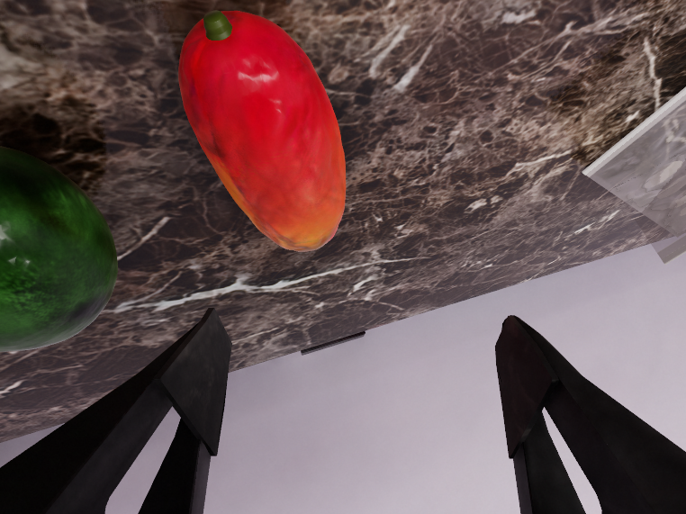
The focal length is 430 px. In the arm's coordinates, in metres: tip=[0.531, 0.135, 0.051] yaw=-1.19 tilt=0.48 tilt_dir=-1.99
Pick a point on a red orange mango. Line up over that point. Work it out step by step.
Red orange mango: at (266, 80)
Where the gripper would land: (313, 180)
Error right in the picture ≈ -0.007 m
Error up in the picture ≈ 0.039 m
Picture right, in the arm's axes = (cos(yaw), sin(yaw)) = (cos(-1.19), sin(-1.19)) = (0.372, -0.928)
Picture up, in the arm's axes = (-sin(yaw), cos(yaw)) = (0.928, 0.372)
Move = error right · picture right + error up · picture up = -0.007 · (0.372, -0.928) + 0.039 · (0.928, 0.372) = (0.034, 0.021) m
New position = tip + move = (0.531, 0.135) + (0.034, 0.021) = (0.565, 0.156) m
Length of the move = √(0.034² + 0.021²) = 0.040 m
Lined up before the move (within 0.02 m)? 0.040 ≥ 0.02, so no
